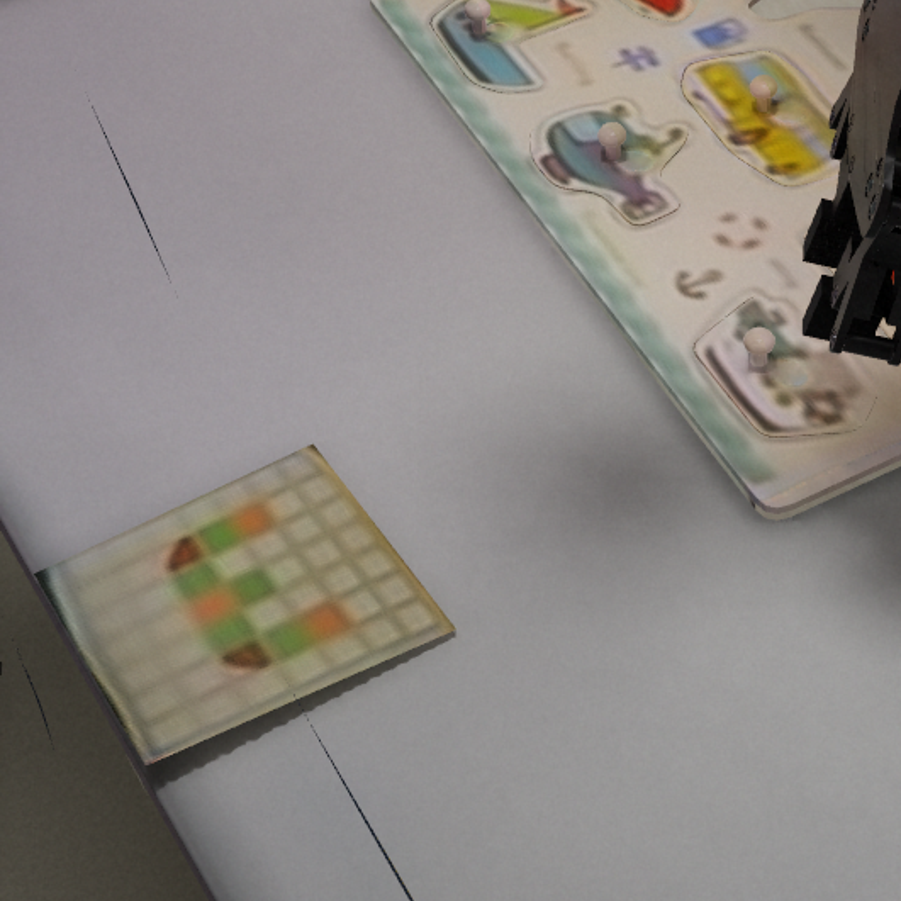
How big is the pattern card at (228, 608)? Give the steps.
True size ≈ 9.2 cm
Edge pixels: (91, 673), (384, 536)
Size in pixels = √((384 − 91)² + (673 − 536)²) = 323 px
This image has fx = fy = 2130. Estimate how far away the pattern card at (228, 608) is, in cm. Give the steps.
Depth = focal length × true size / size in pixels = 2130 × 9.2 / 323 = 60.7 cm
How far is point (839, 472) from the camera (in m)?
0.636
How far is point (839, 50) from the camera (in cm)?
76.3
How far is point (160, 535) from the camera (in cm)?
63.3
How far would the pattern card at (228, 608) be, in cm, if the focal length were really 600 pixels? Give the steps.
Depth = focal length × true size / size in pixels = 600 × 9.2 / 323 = 17.1 cm
